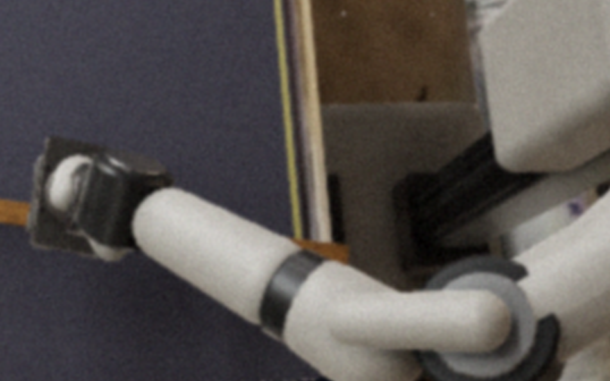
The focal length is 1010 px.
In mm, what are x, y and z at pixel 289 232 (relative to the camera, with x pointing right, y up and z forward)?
(-18, -45, 1097)

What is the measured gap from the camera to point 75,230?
2.571 ft

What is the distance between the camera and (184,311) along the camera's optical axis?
1049 millimetres

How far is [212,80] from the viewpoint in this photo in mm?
1121

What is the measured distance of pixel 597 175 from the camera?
1274 mm

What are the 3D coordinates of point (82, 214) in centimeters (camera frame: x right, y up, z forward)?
(-16.4, -1.8, 73.5)

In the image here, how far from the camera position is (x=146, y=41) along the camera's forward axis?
1115 mm

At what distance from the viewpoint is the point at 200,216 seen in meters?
0.701

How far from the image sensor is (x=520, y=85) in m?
1.019

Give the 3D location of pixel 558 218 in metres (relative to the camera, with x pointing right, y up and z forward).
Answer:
(0.440, -0.050, 1.837)

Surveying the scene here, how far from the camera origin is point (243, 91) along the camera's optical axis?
1.126 metres

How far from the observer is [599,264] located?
1.978ft
